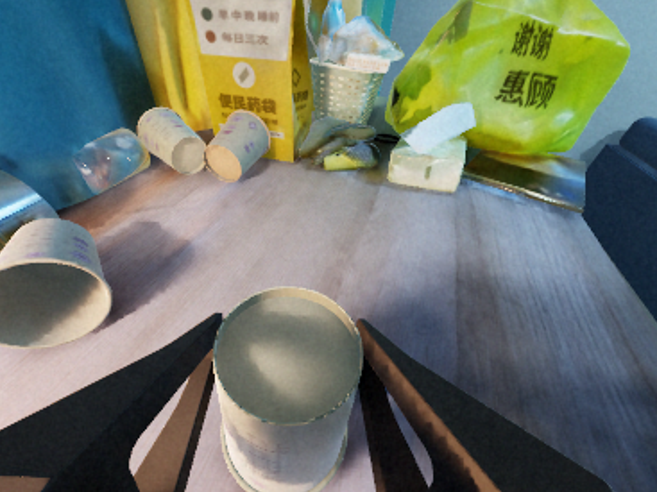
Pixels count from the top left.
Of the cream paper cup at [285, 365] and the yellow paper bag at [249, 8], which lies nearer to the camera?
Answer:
cream paper cup
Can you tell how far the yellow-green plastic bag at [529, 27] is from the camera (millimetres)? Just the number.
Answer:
386
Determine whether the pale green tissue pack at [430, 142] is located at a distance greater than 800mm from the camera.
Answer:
No
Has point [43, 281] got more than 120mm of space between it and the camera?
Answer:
Yes
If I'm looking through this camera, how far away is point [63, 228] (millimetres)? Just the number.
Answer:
184
